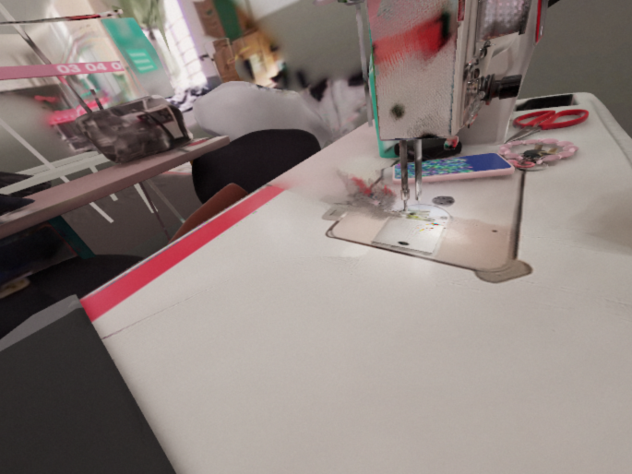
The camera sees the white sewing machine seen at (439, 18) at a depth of 15.6 cm.
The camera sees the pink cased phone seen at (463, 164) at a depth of 35.4 cm.
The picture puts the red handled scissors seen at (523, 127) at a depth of 43.6 cm.
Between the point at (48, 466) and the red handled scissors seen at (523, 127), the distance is 69.9 cm.
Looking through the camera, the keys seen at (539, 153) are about 33.7 cm away.
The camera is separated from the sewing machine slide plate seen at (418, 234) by 25.7 cm.
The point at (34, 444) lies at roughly 15.4 cm from the camera.
